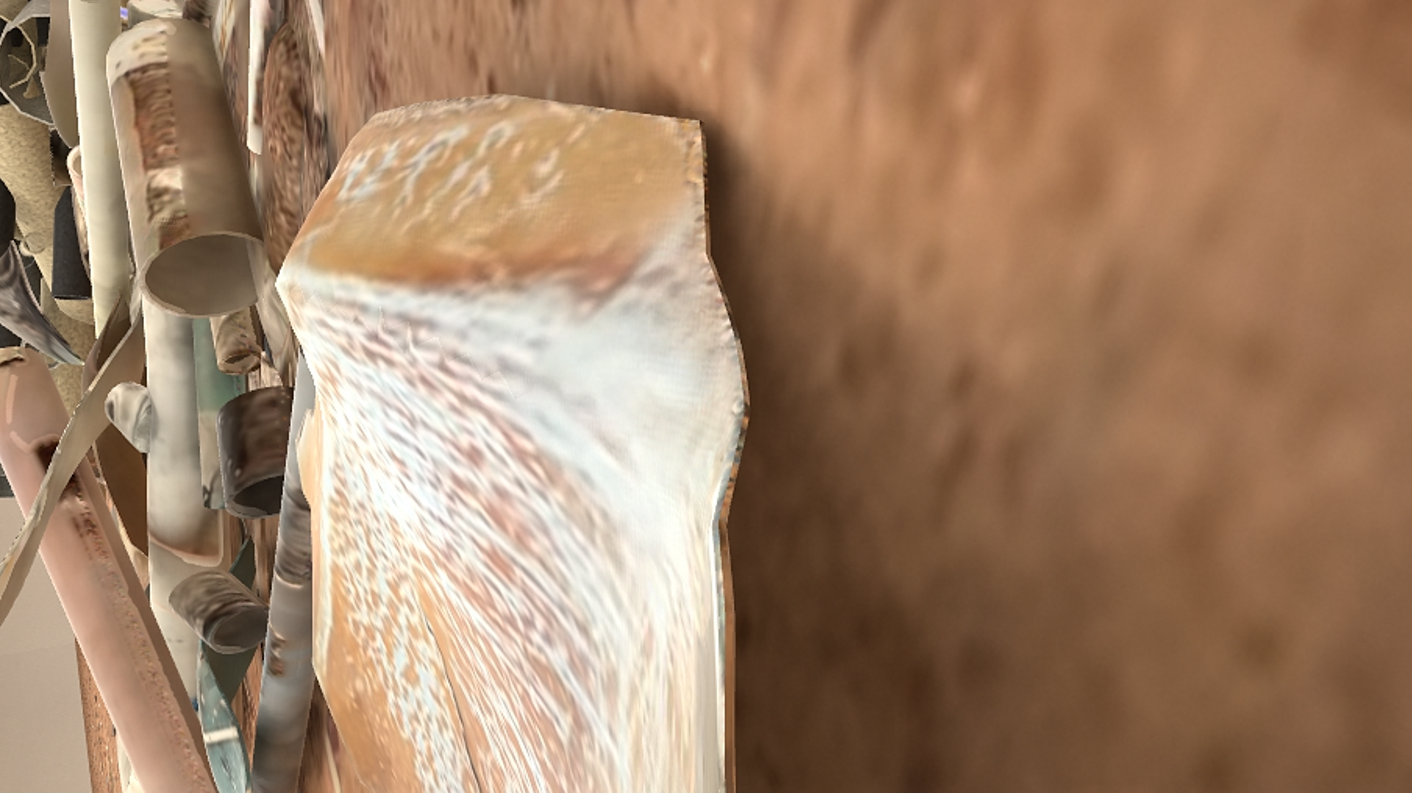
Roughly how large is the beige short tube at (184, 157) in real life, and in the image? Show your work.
Actual size ≈ 13.4 cm
Edge pixels: (163, 17), (210, 318)
Apparent size = √((210 − 163)² + (318 − 17)²) = 305 px
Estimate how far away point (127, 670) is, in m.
0.60
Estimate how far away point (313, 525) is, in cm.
34.7
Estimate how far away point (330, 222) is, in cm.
23.2
